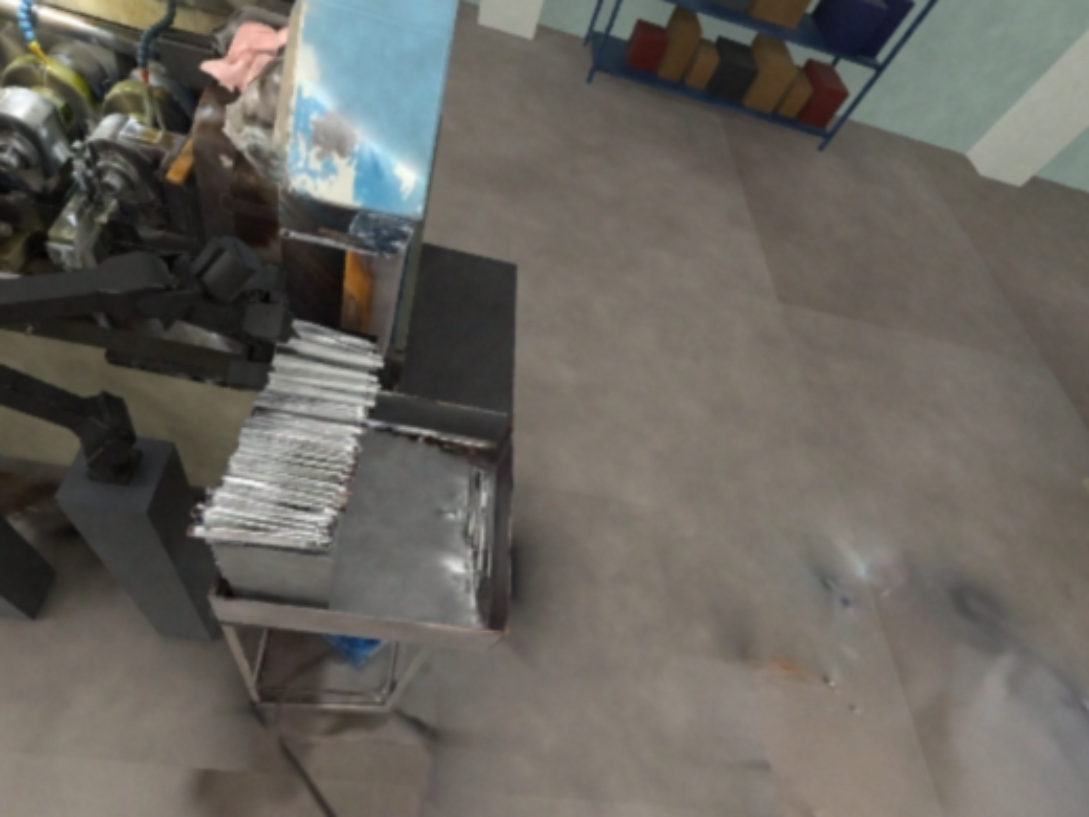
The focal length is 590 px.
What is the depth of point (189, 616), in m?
1.471
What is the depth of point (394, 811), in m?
1.559
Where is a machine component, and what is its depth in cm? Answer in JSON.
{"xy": [124, 149], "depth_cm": 105.2}
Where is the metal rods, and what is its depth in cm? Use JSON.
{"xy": [283, 539], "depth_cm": 73.8}
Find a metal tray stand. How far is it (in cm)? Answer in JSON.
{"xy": [417, 575], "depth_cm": 107.2}
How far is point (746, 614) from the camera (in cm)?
212.3
